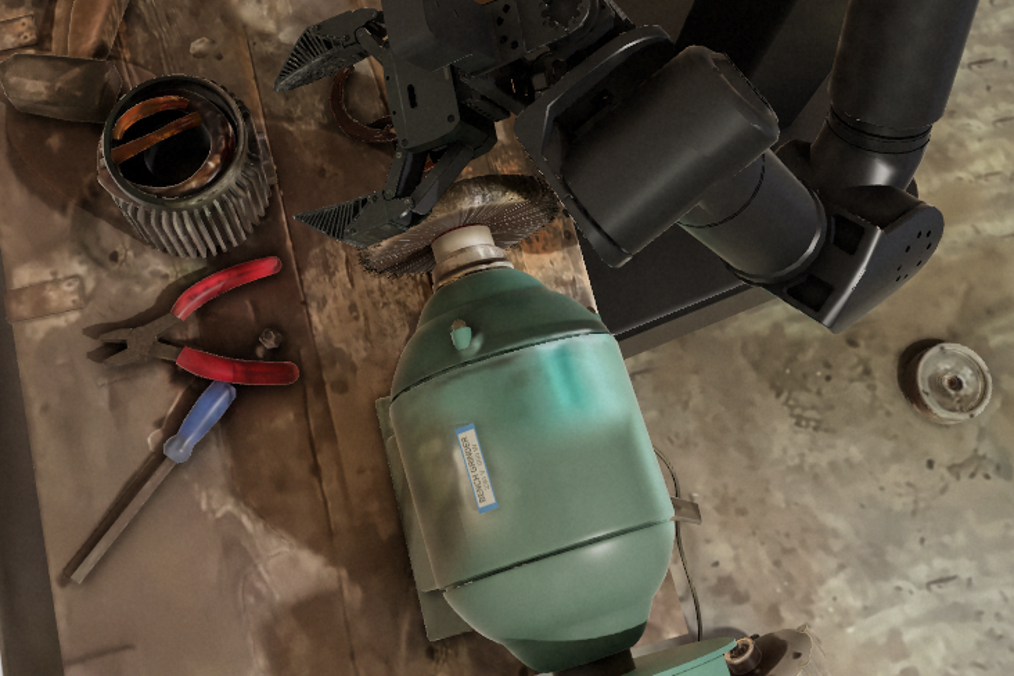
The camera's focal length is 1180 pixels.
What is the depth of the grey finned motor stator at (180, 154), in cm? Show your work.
True size: about 16.8 cm
Edges: (132, 88), (243, 240)
Size in pixels = sqrt((243 - 132)^2 + (240 - 88)^2) = 188 px
Distance from the camera = focal length * true size / size in pixels = 1180 * 16.8 / 188 = 105.4 cm
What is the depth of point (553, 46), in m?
0.695
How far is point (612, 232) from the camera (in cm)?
68.3
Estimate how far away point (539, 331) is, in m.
0.840
